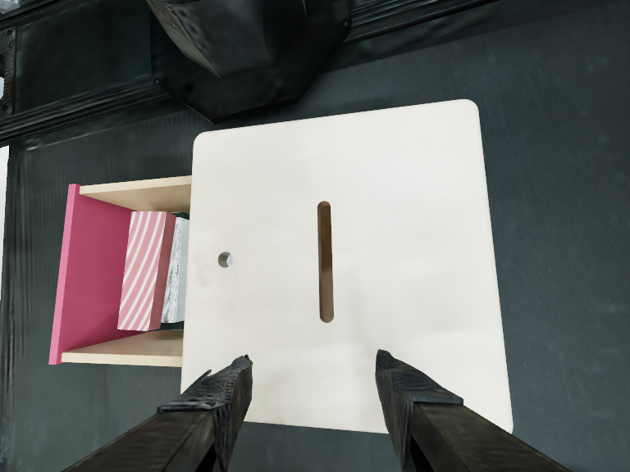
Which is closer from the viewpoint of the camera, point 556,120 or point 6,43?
point 556,120

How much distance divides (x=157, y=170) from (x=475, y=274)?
0.303 metres

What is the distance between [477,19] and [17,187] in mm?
511

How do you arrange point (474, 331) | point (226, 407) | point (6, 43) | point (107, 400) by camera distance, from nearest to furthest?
point (226, 407), point (474, 331), point (107, 400), point (6, 43)

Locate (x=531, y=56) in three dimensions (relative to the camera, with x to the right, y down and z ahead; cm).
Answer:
(18.2, -15.1, 24.0)

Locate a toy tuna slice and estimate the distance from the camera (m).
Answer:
[140,283], 0.179 m

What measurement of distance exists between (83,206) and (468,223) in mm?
233

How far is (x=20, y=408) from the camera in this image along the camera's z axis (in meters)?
0.285

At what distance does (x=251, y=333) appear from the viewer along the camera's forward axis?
0.455 ft

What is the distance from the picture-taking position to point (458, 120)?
135 mm

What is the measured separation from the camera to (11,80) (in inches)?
14.03

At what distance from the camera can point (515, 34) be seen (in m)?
0.245

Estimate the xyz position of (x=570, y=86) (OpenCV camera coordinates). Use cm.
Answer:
(20.7, -12.1, 23.1)

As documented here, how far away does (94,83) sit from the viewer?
1.091 ft

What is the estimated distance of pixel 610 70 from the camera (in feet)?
0.745

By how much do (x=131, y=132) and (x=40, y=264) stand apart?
17.3 centimetres

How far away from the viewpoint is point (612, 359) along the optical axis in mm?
200

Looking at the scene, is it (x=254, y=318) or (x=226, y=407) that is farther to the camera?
(x=254, y=318)
